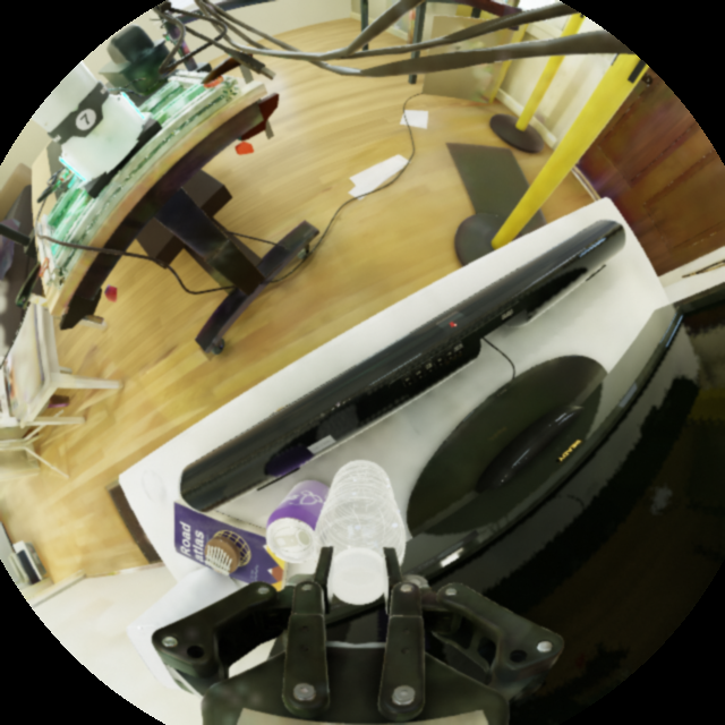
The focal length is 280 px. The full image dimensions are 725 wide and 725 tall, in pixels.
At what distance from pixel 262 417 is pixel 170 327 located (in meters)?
1.04

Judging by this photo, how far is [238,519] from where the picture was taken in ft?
1.16

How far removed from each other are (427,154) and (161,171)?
1.27 m

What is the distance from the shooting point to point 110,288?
444mm

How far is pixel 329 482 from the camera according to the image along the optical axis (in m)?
0.36

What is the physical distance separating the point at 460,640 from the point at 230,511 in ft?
1.27

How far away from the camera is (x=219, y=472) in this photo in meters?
0.28

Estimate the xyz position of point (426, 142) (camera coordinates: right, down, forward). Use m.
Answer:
(0.334, -1.149, 1.145)

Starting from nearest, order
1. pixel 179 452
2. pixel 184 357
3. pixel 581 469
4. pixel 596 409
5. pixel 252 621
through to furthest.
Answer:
pixel 252 621, pixel 581 469, pixel 596 409, pixel 179 452, pixel 184 357

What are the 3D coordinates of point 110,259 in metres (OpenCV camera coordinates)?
(-0.490, -0.199, 0.372)

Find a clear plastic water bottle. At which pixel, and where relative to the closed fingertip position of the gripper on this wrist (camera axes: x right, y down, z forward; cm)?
(361,495), offset (0.2, -2.1, 4.7)

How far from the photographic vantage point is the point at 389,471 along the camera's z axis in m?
0.36

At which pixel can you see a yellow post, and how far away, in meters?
[476,231], 1.035 meters

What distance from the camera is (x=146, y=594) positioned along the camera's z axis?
24.38 inches

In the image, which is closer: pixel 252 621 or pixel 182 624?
pixel 182 624

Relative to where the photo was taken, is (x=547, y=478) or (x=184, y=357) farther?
(x=184, y=357)

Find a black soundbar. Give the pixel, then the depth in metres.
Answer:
(572, 259), 0.302 metres

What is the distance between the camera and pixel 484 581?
17.7cm

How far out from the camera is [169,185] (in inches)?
14.83

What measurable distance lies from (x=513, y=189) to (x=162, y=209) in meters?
1.46
